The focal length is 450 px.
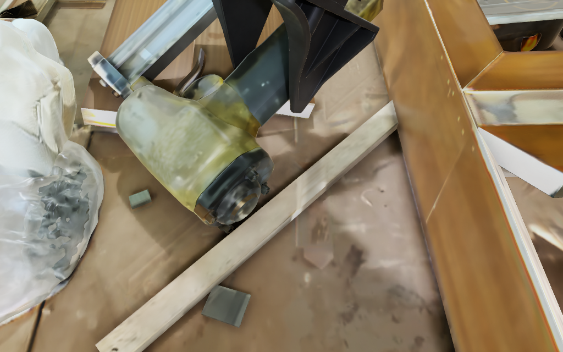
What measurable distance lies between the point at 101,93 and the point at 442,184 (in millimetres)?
277

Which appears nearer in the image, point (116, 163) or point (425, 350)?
point (425, 350)

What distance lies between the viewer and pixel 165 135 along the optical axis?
31.3 cm

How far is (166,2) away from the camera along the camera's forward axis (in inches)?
14.66

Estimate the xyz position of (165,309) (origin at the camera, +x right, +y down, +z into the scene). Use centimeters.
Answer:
(-7.4, 8.6, 28.7)

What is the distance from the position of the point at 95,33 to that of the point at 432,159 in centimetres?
37.0

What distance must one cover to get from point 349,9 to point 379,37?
14.6cm

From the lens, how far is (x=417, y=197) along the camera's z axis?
351 mm

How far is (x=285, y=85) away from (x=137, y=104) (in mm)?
111

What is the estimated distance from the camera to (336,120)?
1.346 ft

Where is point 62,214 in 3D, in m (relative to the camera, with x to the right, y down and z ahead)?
(-0.152, 0.026, 0.310)

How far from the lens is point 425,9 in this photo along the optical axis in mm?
321

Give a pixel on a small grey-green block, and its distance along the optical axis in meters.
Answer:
[134, 201], 0.342 meters

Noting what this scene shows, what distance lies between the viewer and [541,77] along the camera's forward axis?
27.1cm

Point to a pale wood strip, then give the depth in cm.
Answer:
[258,227], 32.7 cm

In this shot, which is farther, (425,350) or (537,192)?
(537,192)

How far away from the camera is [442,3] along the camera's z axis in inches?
12.58

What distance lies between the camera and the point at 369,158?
384 millimetres

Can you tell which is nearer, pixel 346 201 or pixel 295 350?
pixel 295 350

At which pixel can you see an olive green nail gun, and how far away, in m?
[188, 161], 0.302 m

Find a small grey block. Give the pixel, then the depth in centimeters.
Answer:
[233,304], 29.7 centimeters
